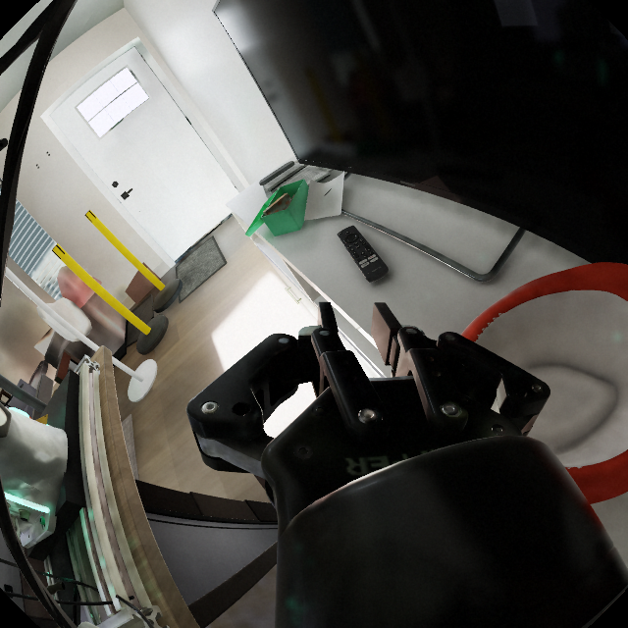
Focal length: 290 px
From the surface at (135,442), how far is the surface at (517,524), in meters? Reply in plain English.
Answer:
distance from the surface at (135,442) to the surface at (517,524) is roughly 1.858 m
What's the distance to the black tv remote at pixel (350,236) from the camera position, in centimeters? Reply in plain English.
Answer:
Along the camera's viewing axis, the black tv remote at pixel (350,236) is 50.0 cm out.
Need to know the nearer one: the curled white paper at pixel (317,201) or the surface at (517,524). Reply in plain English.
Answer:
Measured from the camera, the closer of the curled white paper at pixel (317,201) and the surface at (517,524) is the surface at (517,524).
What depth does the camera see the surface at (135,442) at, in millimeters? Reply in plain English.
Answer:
From the viewpoint of this photo, the surface at (135,442) is 1351 mm away.
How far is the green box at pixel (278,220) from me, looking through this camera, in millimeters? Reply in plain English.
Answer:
The distance between the lens and the green box at pixel (278,220) is 620 mm.
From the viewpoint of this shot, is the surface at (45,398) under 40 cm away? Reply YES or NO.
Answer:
NO
